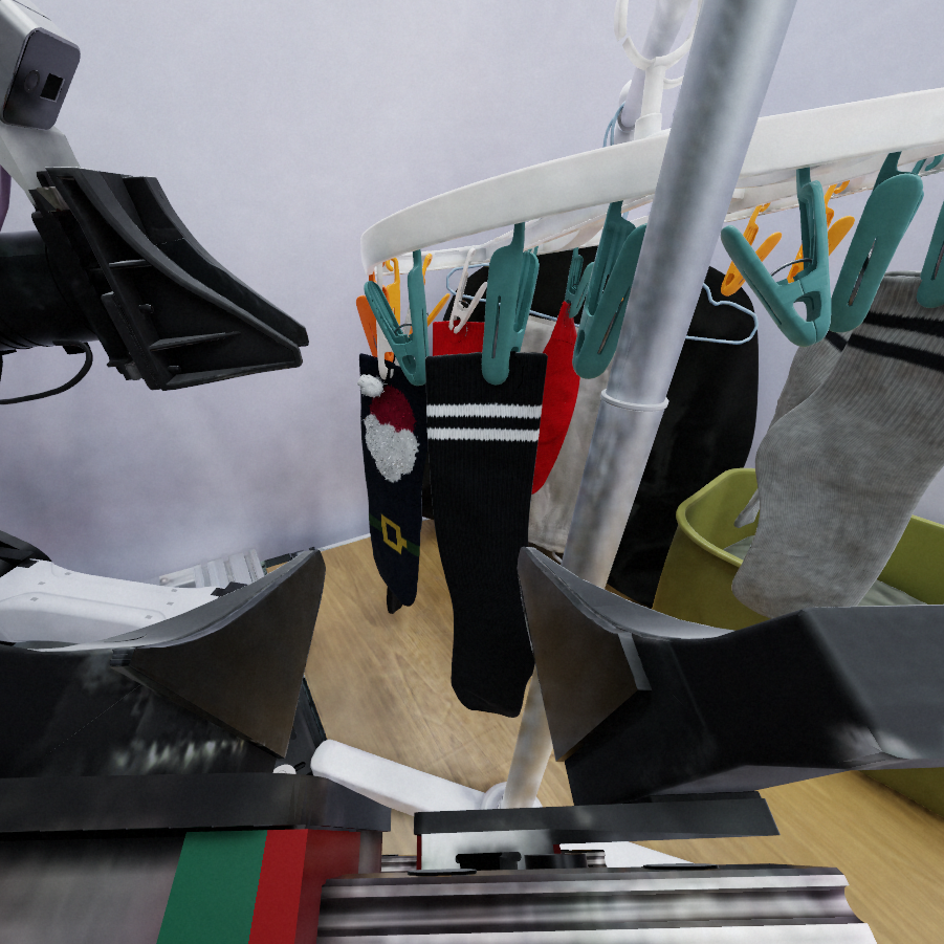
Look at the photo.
the metal clothes rack seen at (x=724, y=106) less than 100 mm from the end effector fingertips
Answer: nope
Is the closest approach of the TCP's axis to the black sock seen at (x=496, y=468) within 40 mm?
Answer: nope
Fingers closer to the white oval clip hanger seen at (x=564, y=206) or the point at (x=858, y=524)? Reply in plain English.
Answer: The white oval clip hanger seen at (x=564, y=206) is nearer.
How far do the arm's fingertips sit from the point at (x=810, y=477)? Reply in plain English.
Answer: The gap is 289 mm.
Tell me whether the jaws would still fall short of the black sock seen at (x=496, y=468) once pushed 50 mm along their axis.
Answer: yep
